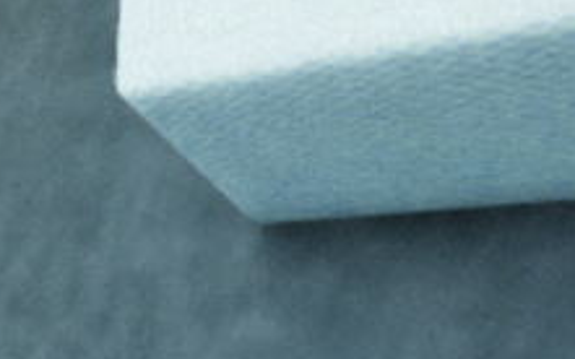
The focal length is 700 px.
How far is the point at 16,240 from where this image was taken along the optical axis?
0.175 m

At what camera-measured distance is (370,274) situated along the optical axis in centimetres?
15.0

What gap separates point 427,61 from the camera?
9.0 centimetres

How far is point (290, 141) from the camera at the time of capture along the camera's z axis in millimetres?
112

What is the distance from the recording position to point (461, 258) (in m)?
0.147

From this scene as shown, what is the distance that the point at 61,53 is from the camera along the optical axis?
191 mm

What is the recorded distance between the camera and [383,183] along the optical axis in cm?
13.1

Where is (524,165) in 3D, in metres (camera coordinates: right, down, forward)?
(0.038, -0.002, 0.124)

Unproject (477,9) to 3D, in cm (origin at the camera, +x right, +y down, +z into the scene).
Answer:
(2.1, -1.9, 8.5)

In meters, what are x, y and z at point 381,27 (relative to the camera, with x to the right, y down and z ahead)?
(0.011, -0.018, 0.088)

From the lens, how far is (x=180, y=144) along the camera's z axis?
112 millimetres

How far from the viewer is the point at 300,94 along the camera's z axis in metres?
0.097
